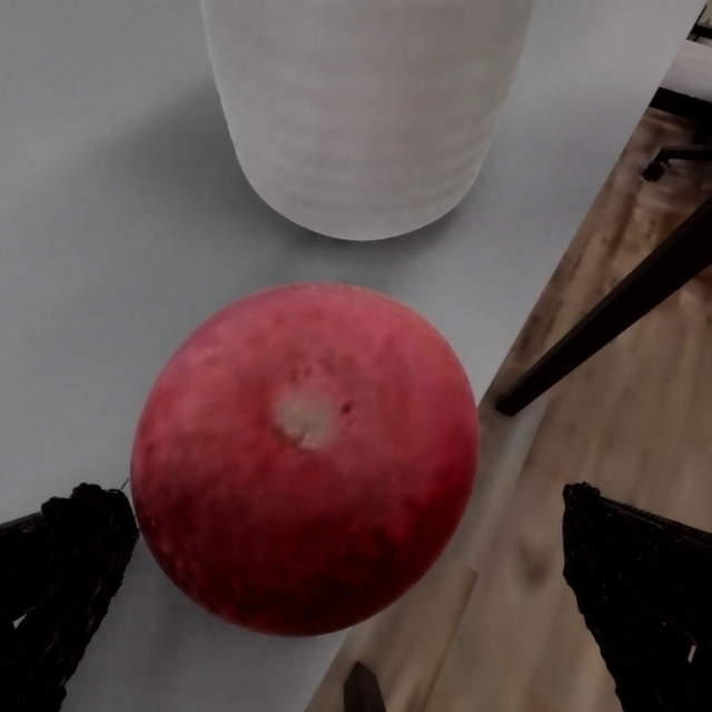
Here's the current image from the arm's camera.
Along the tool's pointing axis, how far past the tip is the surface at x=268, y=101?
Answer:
50 millimetres.
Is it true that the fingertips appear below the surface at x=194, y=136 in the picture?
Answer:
Yes.
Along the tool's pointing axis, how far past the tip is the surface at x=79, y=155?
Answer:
132 millimetres.
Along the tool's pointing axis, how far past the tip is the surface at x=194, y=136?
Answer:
145 millimetres.
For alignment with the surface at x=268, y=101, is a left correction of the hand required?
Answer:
Yes.
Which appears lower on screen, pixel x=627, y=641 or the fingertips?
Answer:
Pixel x=627, y=641.
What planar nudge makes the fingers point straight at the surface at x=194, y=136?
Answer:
Left by 78 millimetres; up by 107 millimetres.
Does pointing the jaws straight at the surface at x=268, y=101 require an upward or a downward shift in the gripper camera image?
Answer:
Up.
